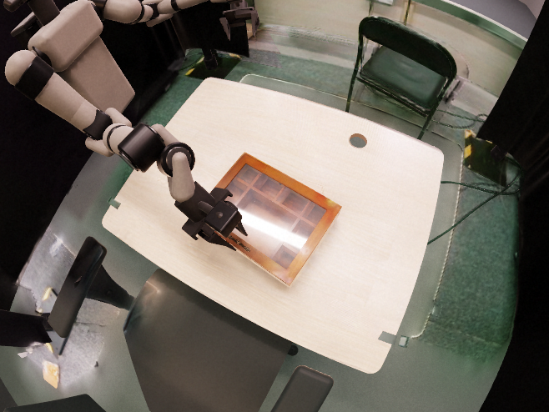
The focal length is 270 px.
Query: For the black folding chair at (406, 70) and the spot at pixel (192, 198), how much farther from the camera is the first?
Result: roughly 26.7 inches
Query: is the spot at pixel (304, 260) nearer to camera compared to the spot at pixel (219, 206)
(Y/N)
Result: N
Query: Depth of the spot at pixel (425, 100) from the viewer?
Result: roughly 39.9 inches
